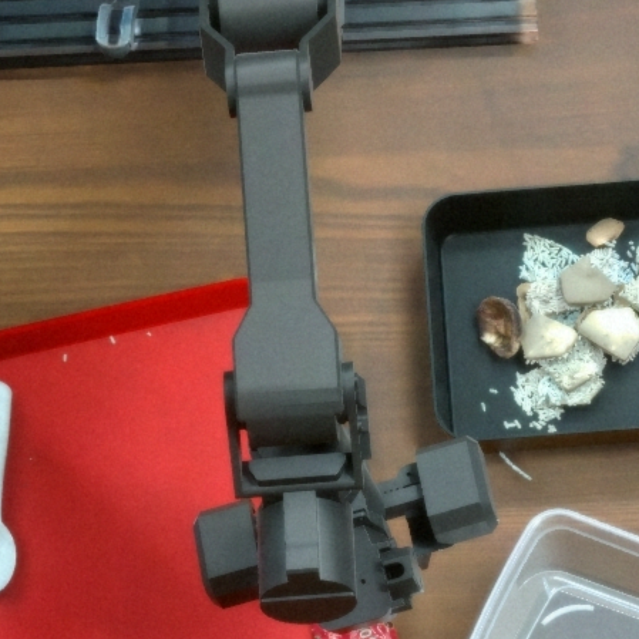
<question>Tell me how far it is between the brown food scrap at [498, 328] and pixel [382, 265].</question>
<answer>0.10 metres</answer>
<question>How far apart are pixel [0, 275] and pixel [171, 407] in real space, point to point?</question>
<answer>0.16 metres</answer>
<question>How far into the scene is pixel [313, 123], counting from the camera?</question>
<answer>2.42 metres</answer>
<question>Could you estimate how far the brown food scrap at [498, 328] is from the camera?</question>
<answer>2.32 metres</answer>
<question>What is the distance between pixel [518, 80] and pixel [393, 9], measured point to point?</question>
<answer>0.10 metres</answer>
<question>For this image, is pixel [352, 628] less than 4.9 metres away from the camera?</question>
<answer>yes</answer>
